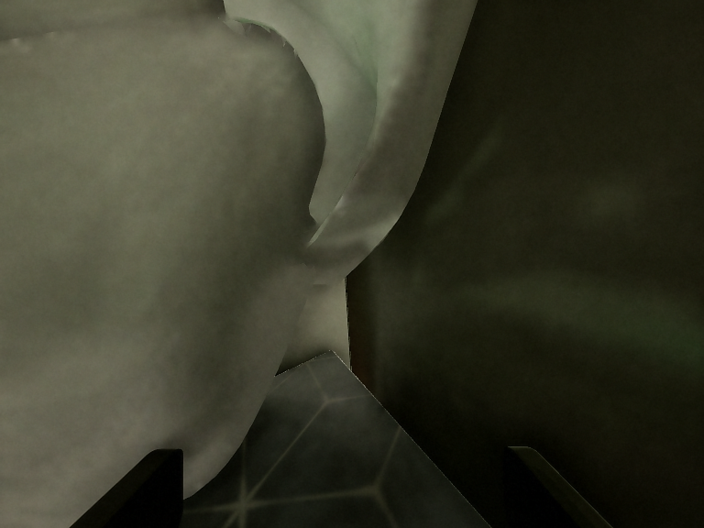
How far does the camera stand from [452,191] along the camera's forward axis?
0.260 ft

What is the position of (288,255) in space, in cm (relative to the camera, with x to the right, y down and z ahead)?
(-2.0, -0.3, 6.5)

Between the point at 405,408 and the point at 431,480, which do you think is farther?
the point at 405,408

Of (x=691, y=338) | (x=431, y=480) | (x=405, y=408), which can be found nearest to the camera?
(x=691, y=338)

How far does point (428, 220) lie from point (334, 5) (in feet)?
0.231

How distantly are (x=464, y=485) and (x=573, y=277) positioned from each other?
95 millimetres

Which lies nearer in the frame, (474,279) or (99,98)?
(99,98)

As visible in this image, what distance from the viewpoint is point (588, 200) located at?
0.048 m

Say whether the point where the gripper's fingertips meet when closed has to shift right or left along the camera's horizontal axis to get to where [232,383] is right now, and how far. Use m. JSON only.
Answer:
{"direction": "left", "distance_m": 0.032}

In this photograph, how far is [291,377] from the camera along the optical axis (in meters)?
0.123

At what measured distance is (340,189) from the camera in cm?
5.5

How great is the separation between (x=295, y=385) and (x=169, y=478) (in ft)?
0.219

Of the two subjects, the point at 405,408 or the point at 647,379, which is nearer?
the point at 647,379

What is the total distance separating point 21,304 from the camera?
0.041m

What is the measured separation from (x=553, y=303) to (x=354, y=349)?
143 millimetres

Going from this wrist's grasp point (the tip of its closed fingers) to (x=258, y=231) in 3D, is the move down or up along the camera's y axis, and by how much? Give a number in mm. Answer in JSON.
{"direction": "up", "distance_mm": 67}

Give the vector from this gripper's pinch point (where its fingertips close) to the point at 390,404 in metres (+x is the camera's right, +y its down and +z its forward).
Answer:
(0.027, 0.030, 0.061)

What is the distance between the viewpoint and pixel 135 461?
0.173 ft

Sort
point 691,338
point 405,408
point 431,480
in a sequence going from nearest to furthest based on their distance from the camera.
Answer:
1. point 691,338
2. point 431,480
3. point 405,408

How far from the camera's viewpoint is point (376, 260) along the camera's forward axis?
0.431 feet

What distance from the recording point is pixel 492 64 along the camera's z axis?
6.3 centimetres

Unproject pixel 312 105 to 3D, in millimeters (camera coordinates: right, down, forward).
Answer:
(-11, -45, 60)

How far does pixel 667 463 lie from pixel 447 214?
2.99 inches

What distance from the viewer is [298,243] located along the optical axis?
66mm

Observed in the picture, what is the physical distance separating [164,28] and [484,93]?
0.281 feet

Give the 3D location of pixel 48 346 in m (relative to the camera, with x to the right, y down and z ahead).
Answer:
(-0.063, 0.017, 0.043)

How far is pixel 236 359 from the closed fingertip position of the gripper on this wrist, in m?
0.045
